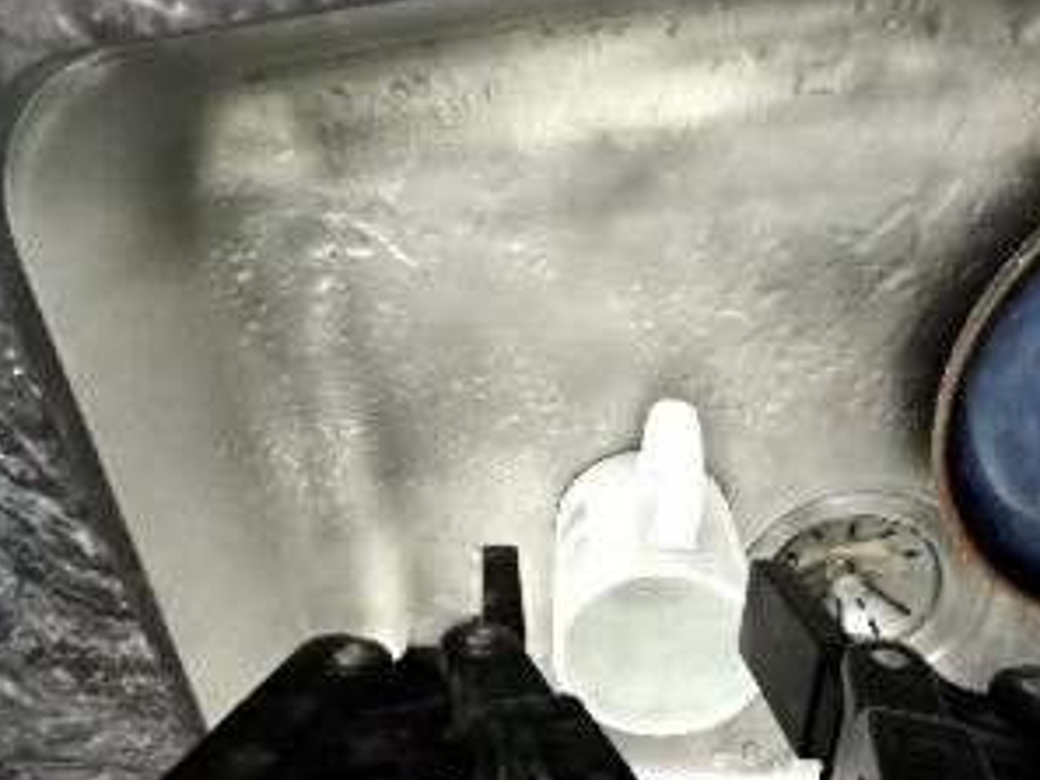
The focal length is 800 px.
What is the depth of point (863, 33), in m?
0.272
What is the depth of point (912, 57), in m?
0.278
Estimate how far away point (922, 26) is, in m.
0.269
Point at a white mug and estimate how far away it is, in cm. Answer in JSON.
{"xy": [625, 561], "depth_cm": 29.2}
